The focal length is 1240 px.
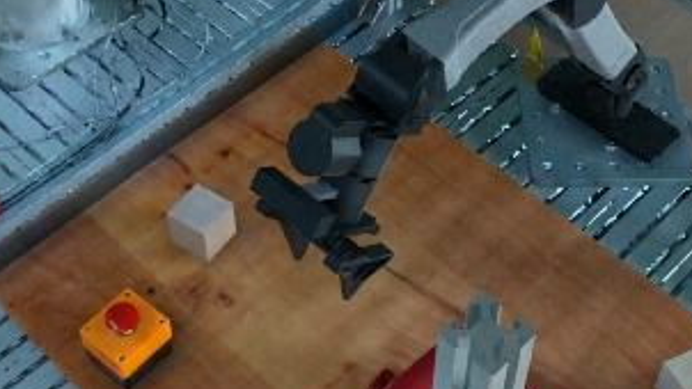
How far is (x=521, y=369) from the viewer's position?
1.756 feet

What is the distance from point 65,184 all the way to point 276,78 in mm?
359

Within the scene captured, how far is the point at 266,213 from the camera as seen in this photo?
1.303 metres

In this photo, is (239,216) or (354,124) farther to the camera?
(239,216)

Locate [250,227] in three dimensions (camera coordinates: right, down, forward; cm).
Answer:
(-12.3, 4.2, 160.5)

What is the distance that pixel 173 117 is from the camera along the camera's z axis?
165.1 centimetres

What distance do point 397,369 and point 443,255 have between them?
176mm

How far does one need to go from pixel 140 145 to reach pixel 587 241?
0.592 meters

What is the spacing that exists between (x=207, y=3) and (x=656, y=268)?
71.7 centimetres

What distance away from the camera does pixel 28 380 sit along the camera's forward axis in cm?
146.8

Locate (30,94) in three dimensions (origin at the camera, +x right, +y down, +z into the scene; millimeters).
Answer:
(-419, -133, 1648)

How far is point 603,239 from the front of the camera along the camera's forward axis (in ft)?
5.246

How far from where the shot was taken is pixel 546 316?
5.003 feet

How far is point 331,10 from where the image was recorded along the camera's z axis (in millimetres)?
1795

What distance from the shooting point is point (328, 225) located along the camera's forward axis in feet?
4.011

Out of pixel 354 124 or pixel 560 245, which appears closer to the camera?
pixel 354 124
